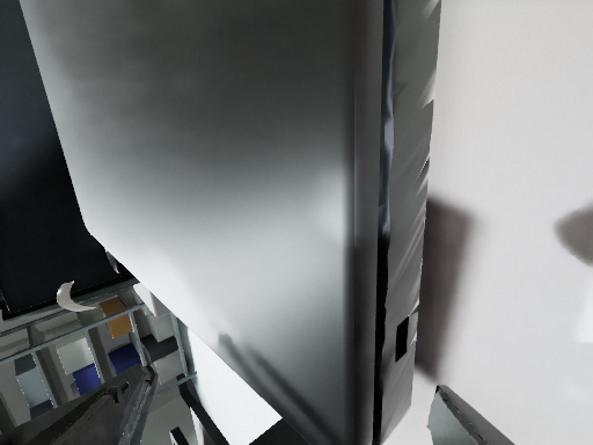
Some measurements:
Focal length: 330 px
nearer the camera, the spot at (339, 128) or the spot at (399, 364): the spot at (339, 128)
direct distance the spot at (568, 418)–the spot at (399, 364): 0.047m
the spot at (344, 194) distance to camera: 0.078m
